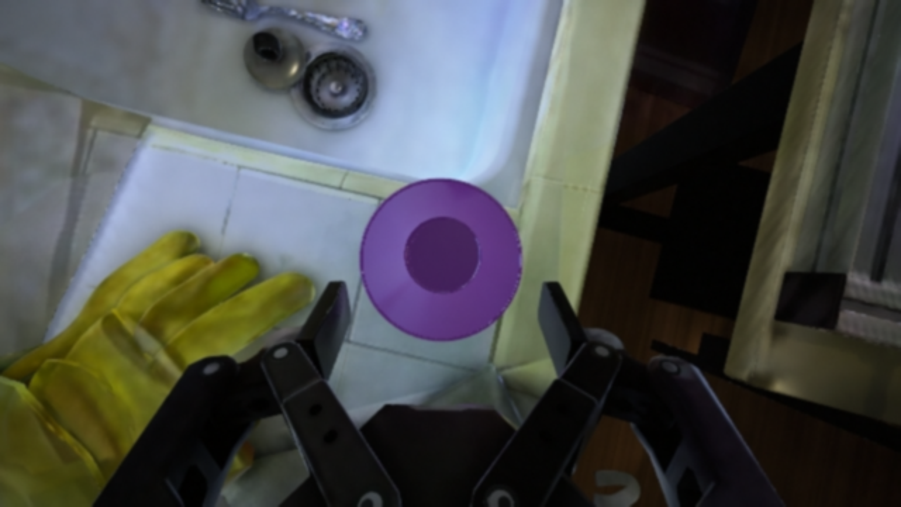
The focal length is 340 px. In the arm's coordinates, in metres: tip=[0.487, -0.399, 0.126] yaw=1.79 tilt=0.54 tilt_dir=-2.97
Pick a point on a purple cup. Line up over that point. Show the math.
Purple cup: pixel (439, 286)
Where the gripper would land: (444, 274)
Error right in the image: about -0.003 m
Error up in the image: about -0.009 m
Image right, in the arm's axes = (cos(yaw), sin(yaw)) = (cos(1.79), sin(1.79)) = (-0.217, 0.976)
Image up, in the arm's axes = (-sin(yaw), cos(yaw)) = (-0.976, -0.217)
Move = error right * image right + error up * image up = -0.003 * (-0.217, 0.976) + (-0.009) * (-0.976, -0.217) = (0.009, -0.001) m
New position = tip + move = (0.487, -0.399) + (0.009, -0.001) = (0.496, -0.400) m
Length of the move = sqrt(0.009^2 + (-0.001)^2) = 0.009 m
Already lined up (within 0.02 m)? 0.009 < 0.02, so yes
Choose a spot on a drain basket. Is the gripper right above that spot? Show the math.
Drain basket: pixel (338, 90)
Where the gripper would land: (444, 274)
Error right in the image: about -0.140 m
Error up in the image: about 0.236 m
Image right, in the arm's axes = (cos(yaw), sin(yaw)) = (cos(1.79), sin(1.79)) = (-0.217, 0.976)
Image up, in the arm's axes = (-sin(yaw), cos(yaw)) = (-0.976, -0.217)
Move = error right * image right + error up * image up = -0.140 * (-0.217, 0.976) + 0.236 * (-0.976, -0.217) = (-0.200, -0.188) m
New position = tip + move = (0.487, -0.399) + (-0.200, -0.188) = (0.287, -0.587) m
Length of the move = sqrt((-0.200)^2 + (-0.188)^2) = 0.274 m
Lined up (within 0.02 m)? 0.274 >= 0.02, so no
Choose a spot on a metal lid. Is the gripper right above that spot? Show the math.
Metal lid: pixel (266, 61)
Where the gripper would land: (444, 274)
Error right in the image: about -0.219 m
Error up in the image: about 0.256 m
Image right, in the arm's axes = (cos(yaw), sin(yaw)) = (cos(1.79), sin(1.79)) = (-0.217, 0.976)
Image up, in the arm's axes = (-sin(yaw), cos(yaw)) = (-0.976, -0.217)
Move = error right * image right + error up * image up = -0.219 * (-0.217, 0.976) + 0.256 * (-0.976, -0.217) = (-0.202, -0.269) m
New position = tip + move = (0.487, -0.399) + (-0.202, -0.269) = (0.285, -0.668) m
Length of the move = sqrt((-0.202)^2 + (-0.269)^2) = 0.336 m
Lined up (within 0.02 m)? 0.336 >= 0.02, so no
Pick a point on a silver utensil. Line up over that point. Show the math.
Silver utensil: pixel (358, 26)
Where the gripper would land: (444, 274)
Error right in the image: about -0.111 m
Error up in the image: about 0.316 m
Image right, in the arm's axes = (cos(yaw), sin(yaw)) = (cos(1.79), sin(1.79)) = (-0.217, 0.976)
Image up, in the arm's axes = (-sin(yaw), cos(yaw)) = (-0.976, -0.217)
Move = error right * image right + error up * image up = -0.111 * (-0.217, 0.976) + 0.316 * (-0.976, -0.217) = (-0.284, -0.177) m
New position = tip + move = (0.487, -0.399) + (-0.284, -0.177) = (0.203, -0.576) m
Length of the move = sqrt((-0.284)^2 + (-0.177)^2) = 0.335 m
Already lined up (within 0.02 m)? 0.335 >= 0.02, so no
